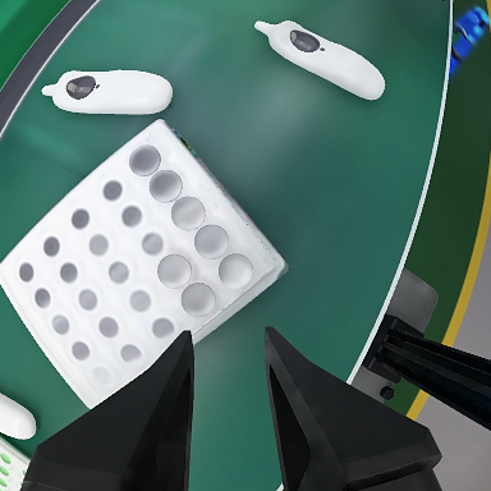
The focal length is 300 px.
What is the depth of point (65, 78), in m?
0.191
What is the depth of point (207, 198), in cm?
17.4
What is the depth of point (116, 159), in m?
0.173
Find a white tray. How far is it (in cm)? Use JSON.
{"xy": [108, 266], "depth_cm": 17.0}
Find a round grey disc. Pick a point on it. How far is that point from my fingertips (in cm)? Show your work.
Where the fingertips would meet: pixel (228, 340), depth ≈ 11.3 cm
Round grey disc: pixel (198, 293), depth ≈ 16.9 cm
Forward = object depth - fingertip depth = 16.9 - 11.3 = 5.6 cm
Right of the fingertips ≈ -1.8 cm
Down from the fingertips ≈ -1.0 cm
Total distance = √(forward² + right² + down²) = √(5.6² + (-1.8)² + (-1.0)²) = 6.0 cm
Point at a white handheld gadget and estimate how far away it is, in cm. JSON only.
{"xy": [145, 88], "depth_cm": 19.0}
